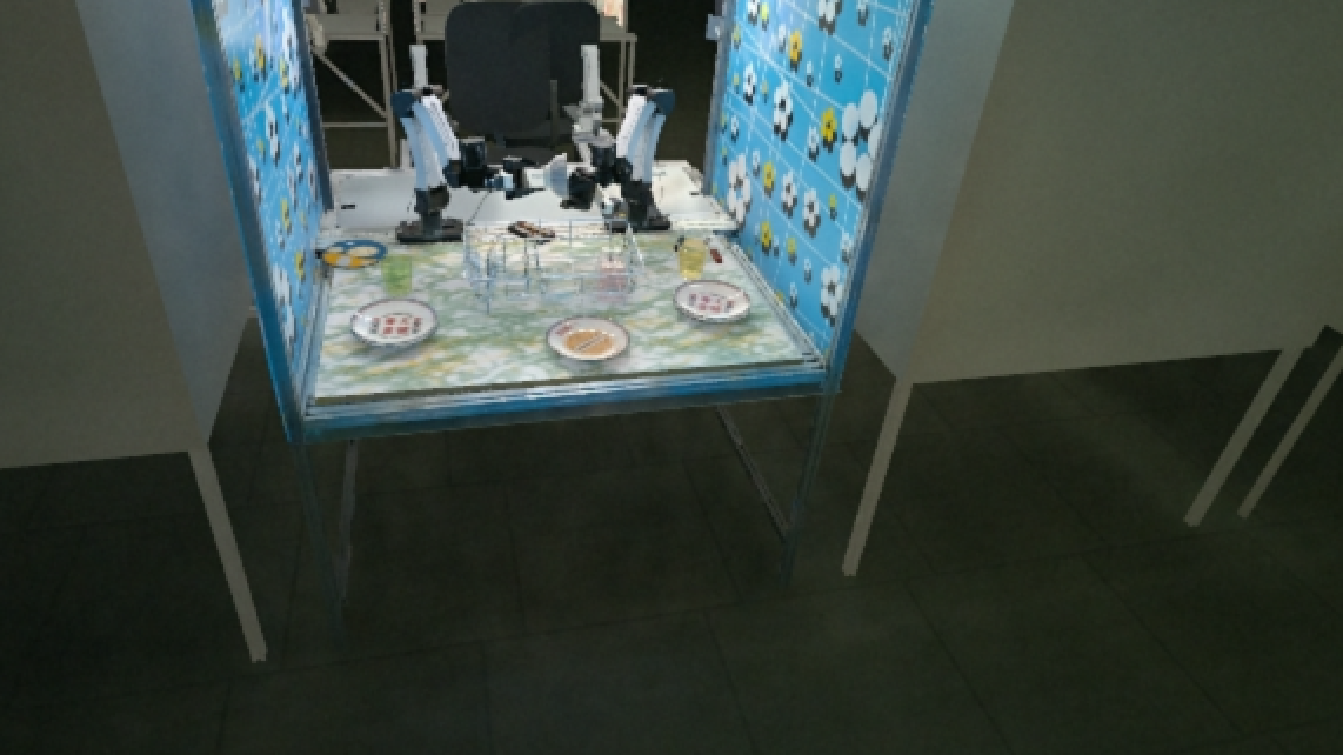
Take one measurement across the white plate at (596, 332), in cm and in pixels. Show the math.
Actual size ~ 19.7 cm
Edge pixels: (546, 338), (630, 338)
Size in pixels = 630 - 546 = 84 px
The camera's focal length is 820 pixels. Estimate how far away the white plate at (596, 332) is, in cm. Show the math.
Distance = focal length * actual size / size in pixels = 820 * 19.7 / 84 = 192.3 cm
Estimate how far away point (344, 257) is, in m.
2.215
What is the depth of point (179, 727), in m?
1.870
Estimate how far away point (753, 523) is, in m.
2.516
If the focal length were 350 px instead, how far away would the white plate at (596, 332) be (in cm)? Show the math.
Distance = focal length * actual size / size in pixels = 350 * 19.7 / 84 = 82.1 cm
